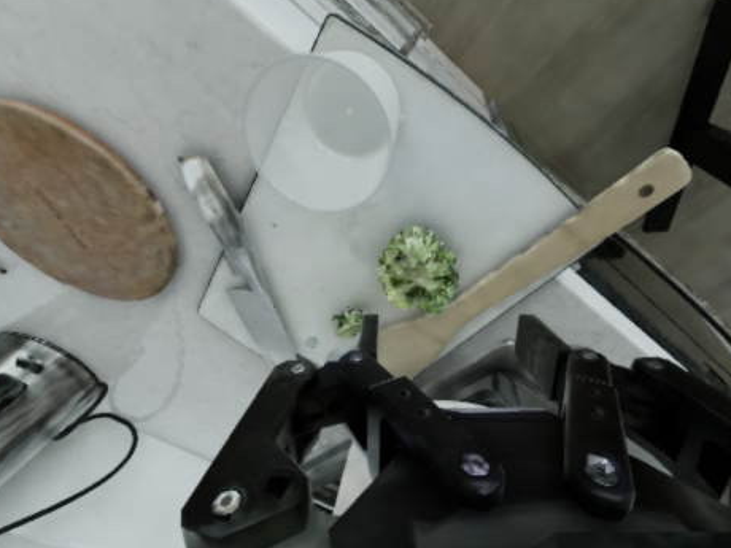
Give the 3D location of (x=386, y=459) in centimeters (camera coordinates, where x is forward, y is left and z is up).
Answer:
(10.1, -0.7, -5.4)

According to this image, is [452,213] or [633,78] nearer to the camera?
[452,213]

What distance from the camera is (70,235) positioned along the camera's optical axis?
1.051 feet

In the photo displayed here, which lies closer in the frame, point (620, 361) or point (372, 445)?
point (372, 445)

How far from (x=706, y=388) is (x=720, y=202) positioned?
1.42 m

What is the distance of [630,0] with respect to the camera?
0.81m

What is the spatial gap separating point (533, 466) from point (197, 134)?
0.27 m

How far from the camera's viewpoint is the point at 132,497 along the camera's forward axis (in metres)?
0.54

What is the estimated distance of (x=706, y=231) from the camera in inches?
42.99

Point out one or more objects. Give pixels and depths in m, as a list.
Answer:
- green vegetable (412, 250): 0.226 m
- round trivet (86, 212): 0.299 m
- steel electric kettle (3, 409): 0.407 m
- wooden spatula (625, 204): 0.196 m
- oven door (626, 240): 0.456 m
- translucent cup (313, 104): 0.208 m

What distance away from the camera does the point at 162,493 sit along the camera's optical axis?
0.56 metres

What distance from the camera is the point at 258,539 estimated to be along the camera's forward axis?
67 mm

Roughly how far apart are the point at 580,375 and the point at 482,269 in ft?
0.51

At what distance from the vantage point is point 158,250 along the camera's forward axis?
1.015ft

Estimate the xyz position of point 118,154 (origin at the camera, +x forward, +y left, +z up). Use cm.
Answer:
(27.1, 18.0, 8.8)

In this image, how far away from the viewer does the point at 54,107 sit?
0.26 m

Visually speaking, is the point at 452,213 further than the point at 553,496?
Yes

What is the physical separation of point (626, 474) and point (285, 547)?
7.0 cm
